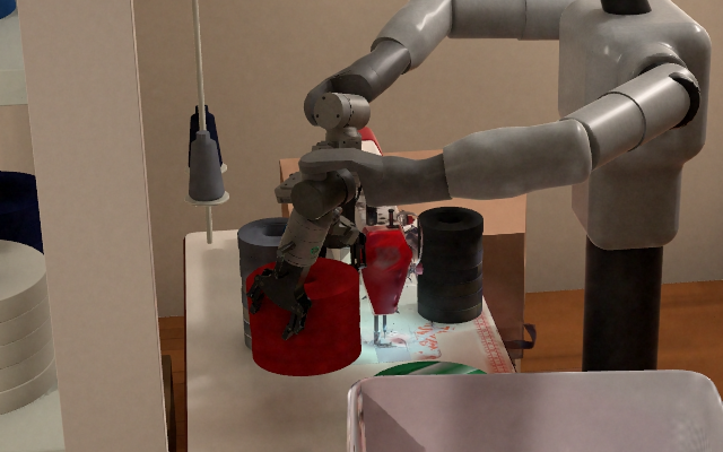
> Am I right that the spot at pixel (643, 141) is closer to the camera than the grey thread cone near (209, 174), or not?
Yes.
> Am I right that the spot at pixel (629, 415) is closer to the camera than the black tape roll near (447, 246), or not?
Yes.
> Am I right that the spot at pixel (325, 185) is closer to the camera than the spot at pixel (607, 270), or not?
Yes.
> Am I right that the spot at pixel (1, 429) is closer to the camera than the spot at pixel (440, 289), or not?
Yes.
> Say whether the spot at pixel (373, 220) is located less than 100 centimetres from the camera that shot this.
No.
